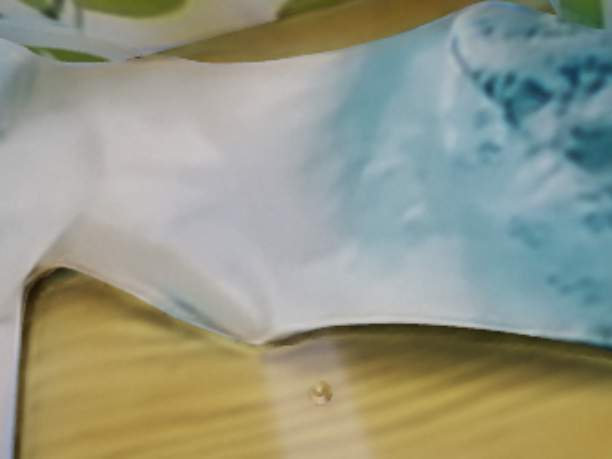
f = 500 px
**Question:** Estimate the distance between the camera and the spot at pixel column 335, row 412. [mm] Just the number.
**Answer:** 167

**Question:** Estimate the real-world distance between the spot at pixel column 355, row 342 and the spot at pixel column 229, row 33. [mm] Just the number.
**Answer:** 204

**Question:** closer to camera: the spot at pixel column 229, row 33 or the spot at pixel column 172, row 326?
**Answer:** spot at pixel column 172, row 326

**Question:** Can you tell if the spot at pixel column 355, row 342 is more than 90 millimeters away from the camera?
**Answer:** yes

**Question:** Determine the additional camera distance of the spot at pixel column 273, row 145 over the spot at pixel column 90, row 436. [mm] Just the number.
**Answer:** 32

